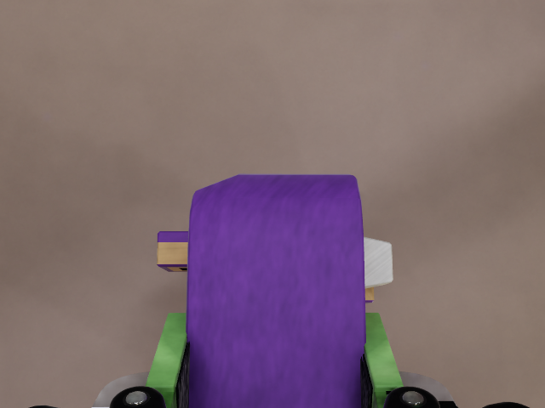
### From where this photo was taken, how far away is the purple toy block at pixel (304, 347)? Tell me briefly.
Around 16.6 cm.

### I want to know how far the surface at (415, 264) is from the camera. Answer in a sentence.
It's roughly 44.7 cm from the lens.

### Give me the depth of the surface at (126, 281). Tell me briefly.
Maybe 44.3 cm.

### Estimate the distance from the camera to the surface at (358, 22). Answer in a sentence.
That's 47.9 cm.

